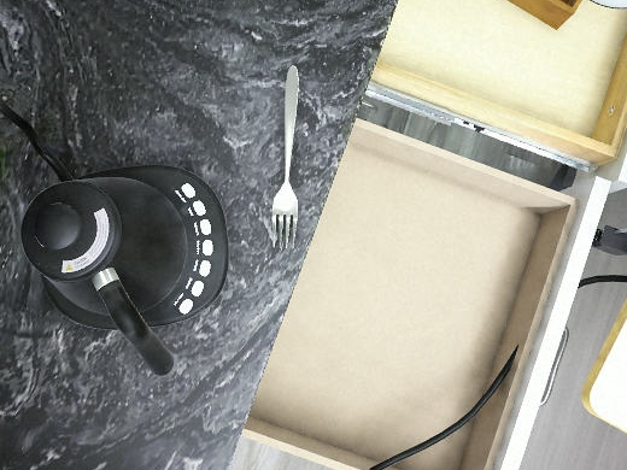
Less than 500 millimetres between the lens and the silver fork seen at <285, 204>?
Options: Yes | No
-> No
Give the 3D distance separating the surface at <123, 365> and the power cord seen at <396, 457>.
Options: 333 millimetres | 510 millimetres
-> 333 millimetres
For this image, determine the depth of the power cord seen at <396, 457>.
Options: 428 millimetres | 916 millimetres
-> 916 millimetres
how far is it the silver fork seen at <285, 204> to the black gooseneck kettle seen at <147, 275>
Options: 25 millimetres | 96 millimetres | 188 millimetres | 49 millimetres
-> 188 millimetres
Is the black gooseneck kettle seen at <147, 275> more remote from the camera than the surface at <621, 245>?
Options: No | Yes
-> No
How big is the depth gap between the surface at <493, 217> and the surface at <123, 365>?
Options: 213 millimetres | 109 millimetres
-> 213 millimetres
